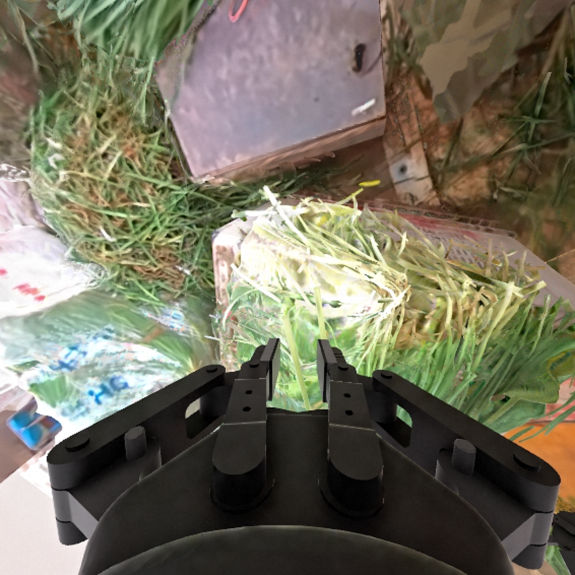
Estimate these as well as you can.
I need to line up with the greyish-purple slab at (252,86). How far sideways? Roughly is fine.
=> 7 cm left
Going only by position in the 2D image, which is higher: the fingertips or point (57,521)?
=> the fingertips
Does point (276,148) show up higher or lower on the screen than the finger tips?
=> higher
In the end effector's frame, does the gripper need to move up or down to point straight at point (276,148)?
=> up
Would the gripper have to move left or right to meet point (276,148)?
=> left
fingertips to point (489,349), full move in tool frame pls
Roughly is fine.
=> 27 cm right, 7 cm down, 18 cm forward
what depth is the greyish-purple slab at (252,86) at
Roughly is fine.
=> 36 cm
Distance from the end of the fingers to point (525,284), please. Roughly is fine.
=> 30 cm
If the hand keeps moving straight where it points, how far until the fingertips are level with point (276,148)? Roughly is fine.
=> 28 cm
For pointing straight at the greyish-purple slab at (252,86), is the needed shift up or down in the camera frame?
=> up
